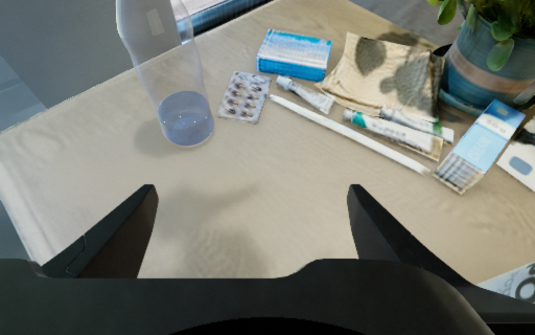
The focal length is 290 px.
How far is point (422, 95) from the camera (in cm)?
40.6
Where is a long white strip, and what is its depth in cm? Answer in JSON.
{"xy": [377, 148], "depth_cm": 37.0}
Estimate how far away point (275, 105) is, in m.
0.417
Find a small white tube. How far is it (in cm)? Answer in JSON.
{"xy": [327, 106], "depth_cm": 41.2}
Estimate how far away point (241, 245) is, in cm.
30.6
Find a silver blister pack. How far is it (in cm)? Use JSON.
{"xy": [254, 89], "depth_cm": 43.2}
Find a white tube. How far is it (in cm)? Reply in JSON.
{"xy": [414, 137], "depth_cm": 37.4}
